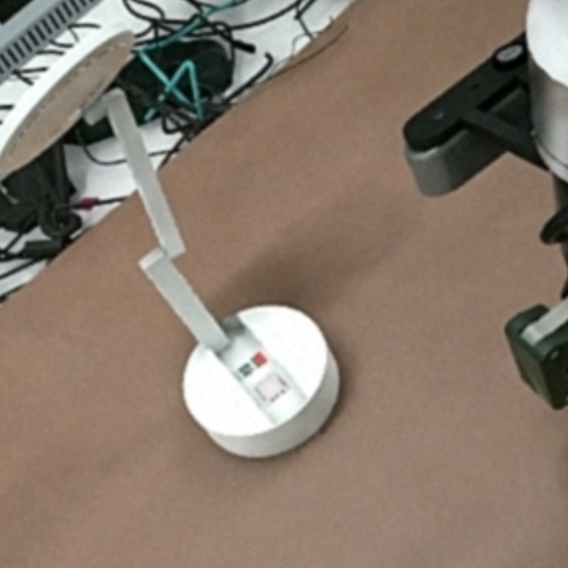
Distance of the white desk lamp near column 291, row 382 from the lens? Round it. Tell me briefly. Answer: Maybe 23in.
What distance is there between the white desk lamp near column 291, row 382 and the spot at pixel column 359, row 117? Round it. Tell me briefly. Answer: I'd say 13in.
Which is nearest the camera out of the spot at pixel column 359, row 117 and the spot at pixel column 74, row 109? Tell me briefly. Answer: the spot at pixel column 74, row 109
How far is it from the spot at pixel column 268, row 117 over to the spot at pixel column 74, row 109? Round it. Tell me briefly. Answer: My estimate is 14in.
